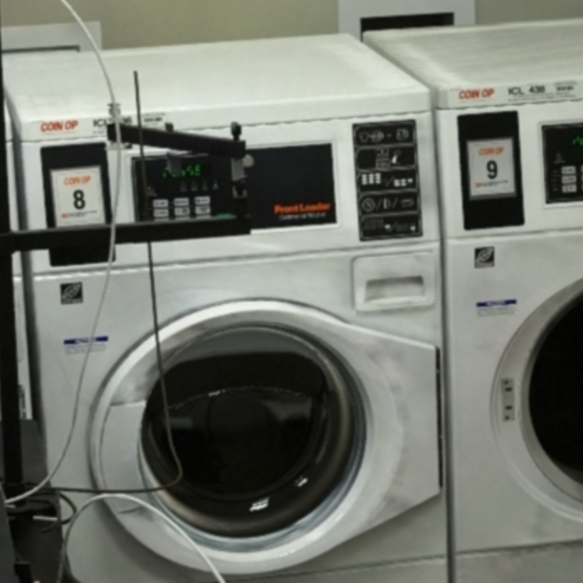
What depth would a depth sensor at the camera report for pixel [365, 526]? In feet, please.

13.2

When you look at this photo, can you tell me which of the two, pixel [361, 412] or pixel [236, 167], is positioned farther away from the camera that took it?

pixel [361, 412]

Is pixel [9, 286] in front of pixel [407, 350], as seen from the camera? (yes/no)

Yes.

